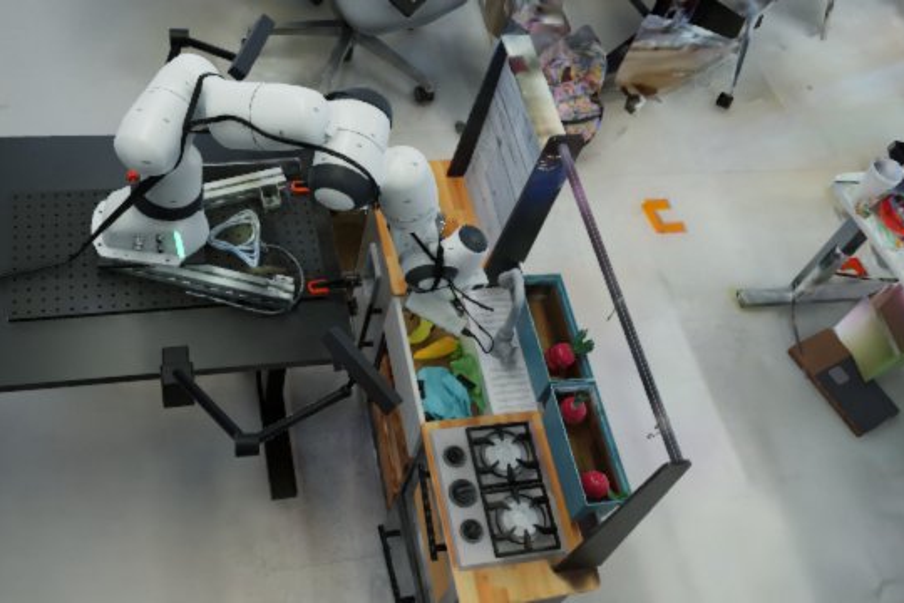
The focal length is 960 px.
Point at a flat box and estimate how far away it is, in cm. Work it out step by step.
Pixel: (842, 372)
Endpoints: (807, 338), (879, 425)
Span in pixels = sqrt((879 - 807)**2 + (425 - 338)**2) = 113 px
Actual span ~ 33.8 cm
Distance = focal length * actual span / span in pixels = 960 * 33.8 / 113 = 287.2 cm
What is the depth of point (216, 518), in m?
2.400
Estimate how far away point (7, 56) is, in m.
3.096
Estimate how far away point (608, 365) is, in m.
2.897
